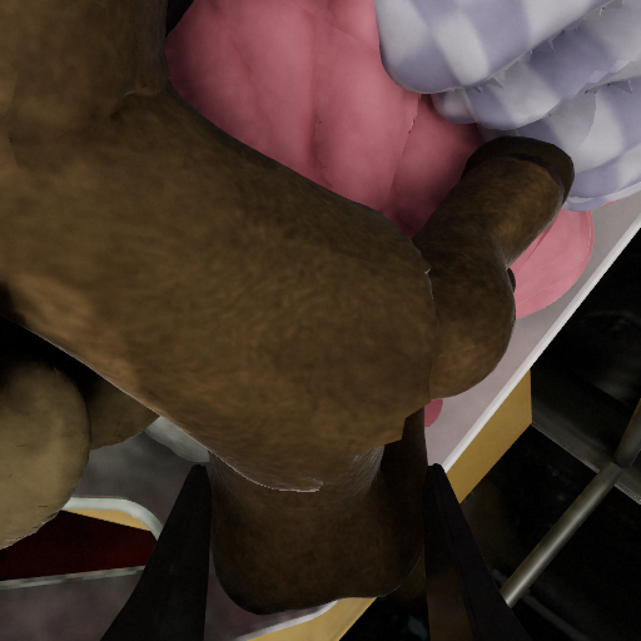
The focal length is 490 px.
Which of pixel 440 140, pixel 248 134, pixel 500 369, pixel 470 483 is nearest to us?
pixel 248 134

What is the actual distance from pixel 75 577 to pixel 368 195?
0.154 m

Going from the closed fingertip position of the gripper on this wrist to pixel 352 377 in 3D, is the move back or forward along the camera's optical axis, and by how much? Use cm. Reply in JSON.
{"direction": "back", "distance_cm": 4.0}

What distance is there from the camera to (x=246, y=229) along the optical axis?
0.064 meters

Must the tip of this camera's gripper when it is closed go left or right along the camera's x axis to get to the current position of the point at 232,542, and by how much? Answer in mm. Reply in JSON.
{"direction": "left", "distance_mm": 21}

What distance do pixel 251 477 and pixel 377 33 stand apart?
11.3 centimetres

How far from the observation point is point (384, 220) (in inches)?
3.38

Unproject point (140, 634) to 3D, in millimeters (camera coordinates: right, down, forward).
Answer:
(-30, 52, 81)

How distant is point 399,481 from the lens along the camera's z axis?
0.432ft

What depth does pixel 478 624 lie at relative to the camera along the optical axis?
0.082 meters

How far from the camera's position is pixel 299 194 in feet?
0.235

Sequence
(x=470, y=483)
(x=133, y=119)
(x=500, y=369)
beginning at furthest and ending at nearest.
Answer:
(x=470, y=483), (x=500, y=369), (x=133, y=119)

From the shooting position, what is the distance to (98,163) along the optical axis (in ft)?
0.176

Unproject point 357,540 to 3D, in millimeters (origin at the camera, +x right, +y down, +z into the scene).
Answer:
(9, 51, 113)

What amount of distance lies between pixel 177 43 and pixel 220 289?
0.102m

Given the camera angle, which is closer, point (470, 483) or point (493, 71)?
point (493, 71)

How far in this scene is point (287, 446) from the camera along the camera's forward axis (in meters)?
0.075

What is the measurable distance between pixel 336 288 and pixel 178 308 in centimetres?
2.2

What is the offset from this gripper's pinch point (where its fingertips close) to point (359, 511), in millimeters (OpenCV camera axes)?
(9, 8, 2)

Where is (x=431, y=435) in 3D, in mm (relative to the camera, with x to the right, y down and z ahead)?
(57, 59, 251)

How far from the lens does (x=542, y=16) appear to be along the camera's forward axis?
114 mm

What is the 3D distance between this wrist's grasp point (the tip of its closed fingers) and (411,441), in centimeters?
4.7

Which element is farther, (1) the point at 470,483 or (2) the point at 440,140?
(1) the point at 470,483

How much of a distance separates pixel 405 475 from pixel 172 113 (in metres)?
0.110

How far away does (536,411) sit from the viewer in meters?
1.160

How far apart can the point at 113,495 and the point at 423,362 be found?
17.7cm
